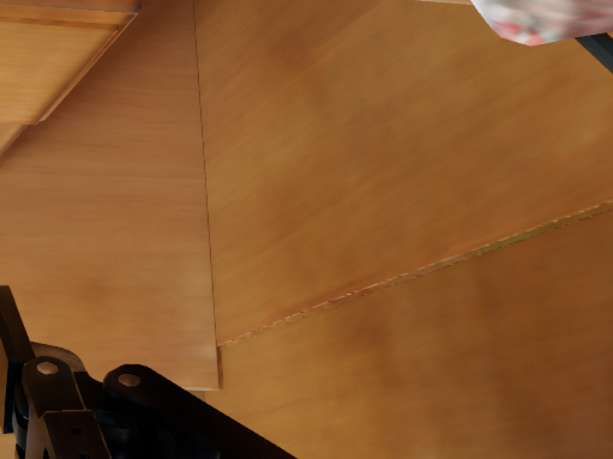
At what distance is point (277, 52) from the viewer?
531 mm

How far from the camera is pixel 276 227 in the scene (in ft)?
1.736

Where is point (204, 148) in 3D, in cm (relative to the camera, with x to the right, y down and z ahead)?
(-4.0, -3.2, 59.1)

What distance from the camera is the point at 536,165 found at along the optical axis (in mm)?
389

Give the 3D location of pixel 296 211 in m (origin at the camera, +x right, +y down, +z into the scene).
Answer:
(-0.003, -0.006, 0.514)

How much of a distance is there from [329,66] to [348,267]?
2.66 inches

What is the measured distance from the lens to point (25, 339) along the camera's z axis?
35.9 cm

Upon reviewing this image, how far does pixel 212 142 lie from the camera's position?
58.3 cm

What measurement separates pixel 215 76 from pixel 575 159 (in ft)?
0.770

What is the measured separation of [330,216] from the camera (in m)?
0.492

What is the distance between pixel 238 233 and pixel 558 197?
0.655ft

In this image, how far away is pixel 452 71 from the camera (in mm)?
425

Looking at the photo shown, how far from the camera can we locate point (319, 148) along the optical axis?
49.9 cm

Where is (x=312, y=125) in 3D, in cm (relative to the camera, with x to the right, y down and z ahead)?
(0.2, -3.5, 50.5)

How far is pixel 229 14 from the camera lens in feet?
1.871
